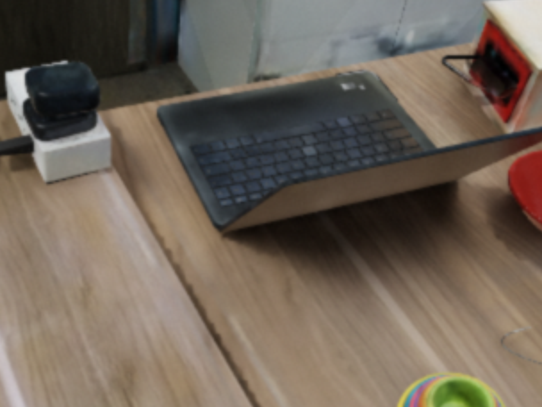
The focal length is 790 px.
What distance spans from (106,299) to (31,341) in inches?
3.06

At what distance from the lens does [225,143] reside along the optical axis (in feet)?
3.10

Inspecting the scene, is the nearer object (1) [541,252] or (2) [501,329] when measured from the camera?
(2) [501,329]

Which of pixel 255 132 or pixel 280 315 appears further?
pixel 255 132

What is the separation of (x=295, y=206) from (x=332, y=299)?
0.10m

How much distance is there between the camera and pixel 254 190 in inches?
35.11

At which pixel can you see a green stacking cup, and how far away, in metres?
(451, 397), 0.677 metres

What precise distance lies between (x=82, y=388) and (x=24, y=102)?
0.31m

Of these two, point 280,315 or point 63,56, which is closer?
point 280,315

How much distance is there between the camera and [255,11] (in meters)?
1.98

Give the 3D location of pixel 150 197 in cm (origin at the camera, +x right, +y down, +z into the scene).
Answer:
(-13.5, -0.7, 88.0)

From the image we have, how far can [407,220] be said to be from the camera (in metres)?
0.90

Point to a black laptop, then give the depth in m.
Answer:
[343, 145], 0.969 m

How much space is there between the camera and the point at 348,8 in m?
2.09

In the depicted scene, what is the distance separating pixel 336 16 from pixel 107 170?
1.39 metres

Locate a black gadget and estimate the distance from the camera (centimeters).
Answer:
(36,124), 76.2 centimeters

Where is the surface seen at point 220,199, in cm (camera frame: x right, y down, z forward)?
(-5.7, -0.5, 87.5)

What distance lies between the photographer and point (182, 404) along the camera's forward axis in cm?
63.5

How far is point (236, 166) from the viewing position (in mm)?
917

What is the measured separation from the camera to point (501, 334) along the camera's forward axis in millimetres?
799
